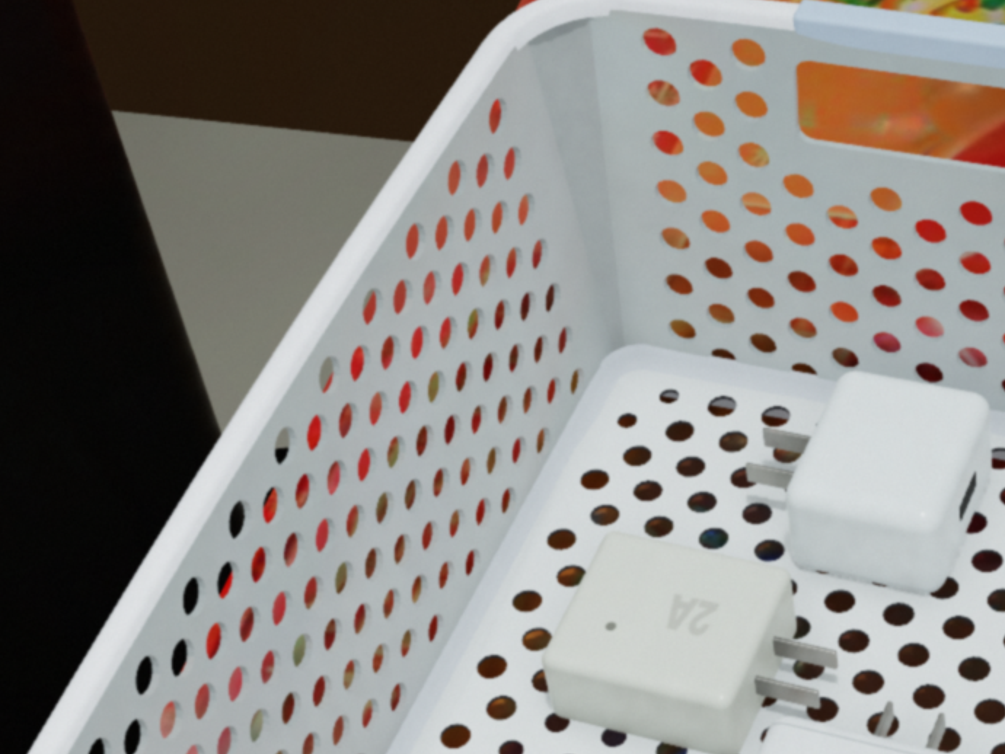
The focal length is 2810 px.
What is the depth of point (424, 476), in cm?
68.8
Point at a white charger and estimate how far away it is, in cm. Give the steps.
Pixel: (897, 492)
Endpoints: (845, 576), (888, 377)
Size in the image = √((888 - 845)² + (576 - 377)²) = 204 px
True size ≈ 5.2 cm
Depth = focal length · true size / size in the image = 2810 · 5.2 / 204 = 71.6 cm
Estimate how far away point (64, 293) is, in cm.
82.9
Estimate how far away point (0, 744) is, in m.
0.922
